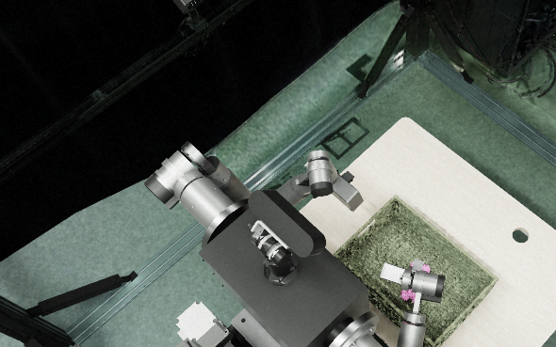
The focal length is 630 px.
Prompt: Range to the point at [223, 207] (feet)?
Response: 4.4 ft.

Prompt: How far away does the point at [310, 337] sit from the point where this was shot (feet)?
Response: 3.7 ft.

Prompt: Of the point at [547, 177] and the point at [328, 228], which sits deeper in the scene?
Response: The point at [547, 177].

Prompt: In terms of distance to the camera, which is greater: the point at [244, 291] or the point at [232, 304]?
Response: The point at [232, 304].

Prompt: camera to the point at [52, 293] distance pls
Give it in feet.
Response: 8.7 ft.

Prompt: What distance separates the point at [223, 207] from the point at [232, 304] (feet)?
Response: 4.1 ft.

